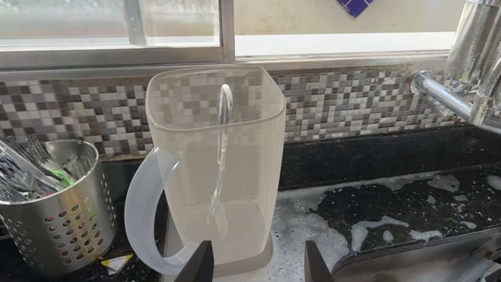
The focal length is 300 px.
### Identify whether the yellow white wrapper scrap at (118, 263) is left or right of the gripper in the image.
Left

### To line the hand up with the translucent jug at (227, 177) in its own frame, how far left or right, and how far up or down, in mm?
Left by 45 millimeters; down by 115 millimeters

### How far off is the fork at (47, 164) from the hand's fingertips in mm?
~402 millimeters

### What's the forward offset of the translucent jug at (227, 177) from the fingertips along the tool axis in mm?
~167 millimeters

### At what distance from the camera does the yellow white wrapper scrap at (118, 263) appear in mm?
~402 millimeters

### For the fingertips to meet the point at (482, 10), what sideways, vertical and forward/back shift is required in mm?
Right by 266 millimeters; up by 27 millimeters; forward by 315 millimeters

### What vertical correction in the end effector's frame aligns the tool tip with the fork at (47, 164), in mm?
Down by 152 millimeters

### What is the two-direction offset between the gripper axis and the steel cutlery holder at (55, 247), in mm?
Left by 256 millimeters; down by 219 millimeters

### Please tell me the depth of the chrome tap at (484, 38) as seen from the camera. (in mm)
~395 millimeters

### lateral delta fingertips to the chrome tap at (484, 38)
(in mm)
Right by 276 millimeters

